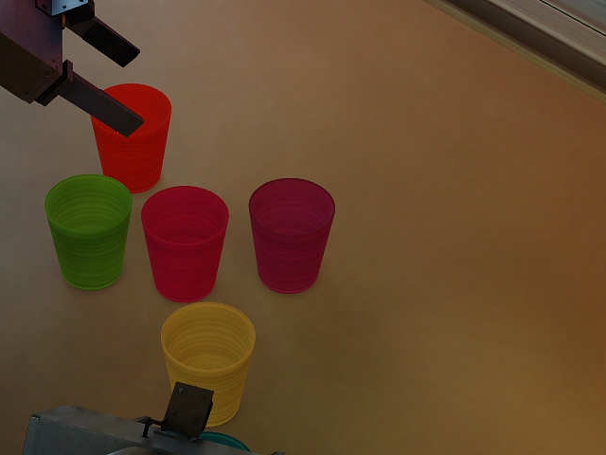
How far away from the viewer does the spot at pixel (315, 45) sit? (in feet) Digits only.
6
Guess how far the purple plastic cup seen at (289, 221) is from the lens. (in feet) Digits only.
5
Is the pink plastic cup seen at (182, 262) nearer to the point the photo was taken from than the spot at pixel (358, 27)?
yep
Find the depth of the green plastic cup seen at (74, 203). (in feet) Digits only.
5
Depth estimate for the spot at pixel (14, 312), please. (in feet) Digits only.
5
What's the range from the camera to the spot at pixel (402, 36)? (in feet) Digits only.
6
